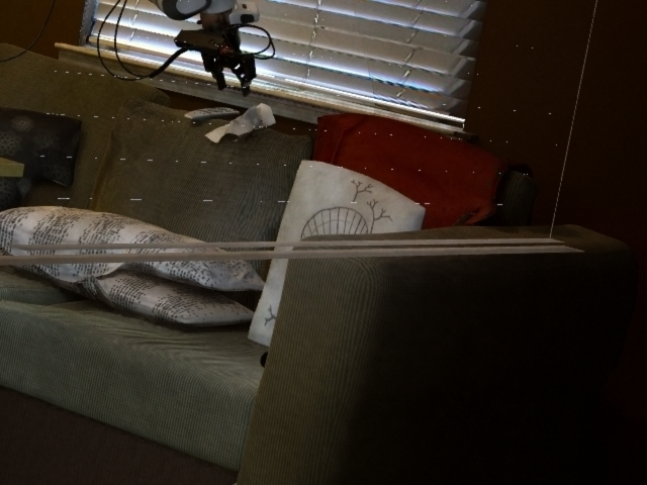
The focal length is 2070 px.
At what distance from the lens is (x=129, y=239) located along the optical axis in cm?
439.4

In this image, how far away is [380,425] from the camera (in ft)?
12.334

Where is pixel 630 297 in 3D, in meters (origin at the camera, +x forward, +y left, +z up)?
(4.358, -0.647, -0.116)

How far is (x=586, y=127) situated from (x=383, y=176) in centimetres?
51.7

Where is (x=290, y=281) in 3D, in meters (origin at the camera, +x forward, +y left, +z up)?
(3.697, 0.059, -0.070)

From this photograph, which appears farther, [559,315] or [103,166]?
[103,166]

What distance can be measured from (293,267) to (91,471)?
0.646 m

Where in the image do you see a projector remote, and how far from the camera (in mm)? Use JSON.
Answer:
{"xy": [219, 111], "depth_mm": 4821}

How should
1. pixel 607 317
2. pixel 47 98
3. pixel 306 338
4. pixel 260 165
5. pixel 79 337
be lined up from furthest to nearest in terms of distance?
pixel 47 98, pixel 260 165, pixel 607 317, pixel 79 337, pixel 306 338

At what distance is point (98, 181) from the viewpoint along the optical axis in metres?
4.825

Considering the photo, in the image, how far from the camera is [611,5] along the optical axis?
4577mm

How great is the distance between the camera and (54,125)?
491.6 cm

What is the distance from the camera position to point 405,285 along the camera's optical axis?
3.683 metres

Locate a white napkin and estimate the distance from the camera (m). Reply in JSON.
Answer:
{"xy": [255, 115], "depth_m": 4.710}

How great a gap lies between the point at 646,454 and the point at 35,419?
4.448 ft

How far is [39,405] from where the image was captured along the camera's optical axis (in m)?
4.088

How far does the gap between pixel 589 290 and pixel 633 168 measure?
1.471 ft

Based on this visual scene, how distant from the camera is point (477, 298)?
3.870 m

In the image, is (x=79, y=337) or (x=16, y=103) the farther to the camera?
(x=16, y=103)
